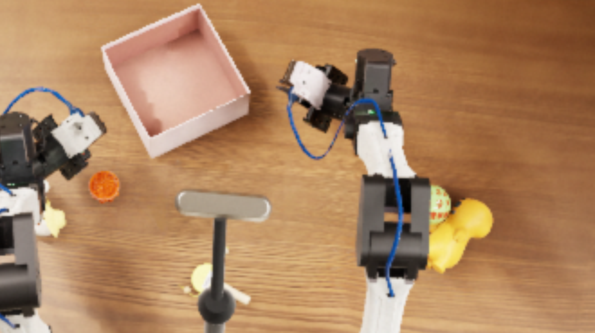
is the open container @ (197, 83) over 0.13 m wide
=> Yep
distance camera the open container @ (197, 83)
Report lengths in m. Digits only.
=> 2.16
